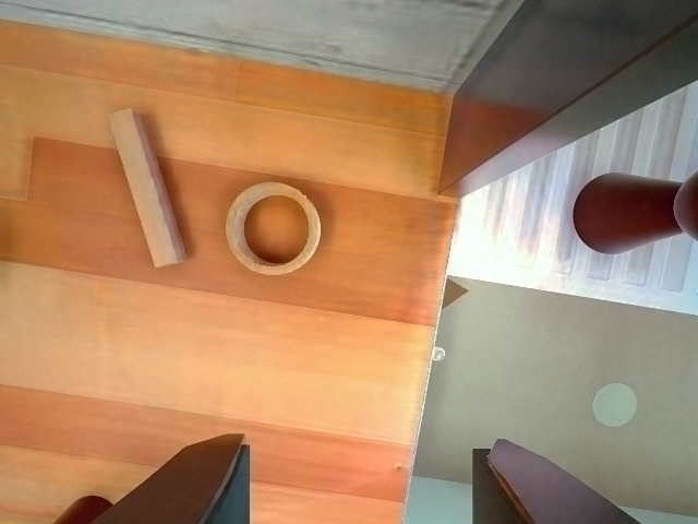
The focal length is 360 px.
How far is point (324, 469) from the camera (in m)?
0.181
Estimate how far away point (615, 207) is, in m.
0.152
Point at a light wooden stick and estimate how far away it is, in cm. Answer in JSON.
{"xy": [121, 124], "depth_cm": 15.8}
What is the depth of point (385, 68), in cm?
15.3
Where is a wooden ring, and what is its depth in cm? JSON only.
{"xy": [237, 240], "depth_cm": 15.8}
